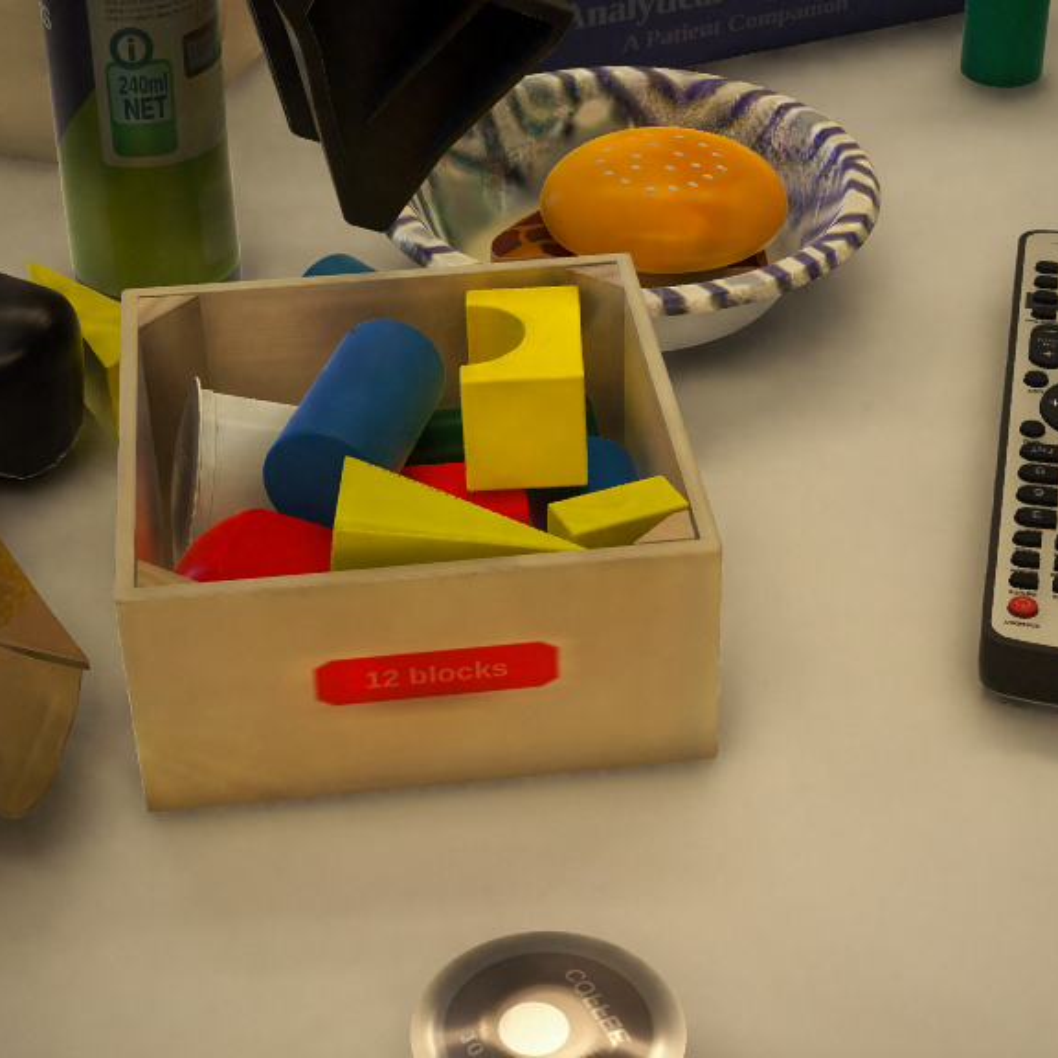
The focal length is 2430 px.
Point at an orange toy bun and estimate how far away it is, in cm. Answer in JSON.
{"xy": [704, 215], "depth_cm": 69.8}
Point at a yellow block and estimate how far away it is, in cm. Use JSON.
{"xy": [504, 399], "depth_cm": 57.7}
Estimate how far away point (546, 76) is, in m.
0.771
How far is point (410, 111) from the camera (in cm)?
57.4
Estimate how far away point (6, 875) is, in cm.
53.3
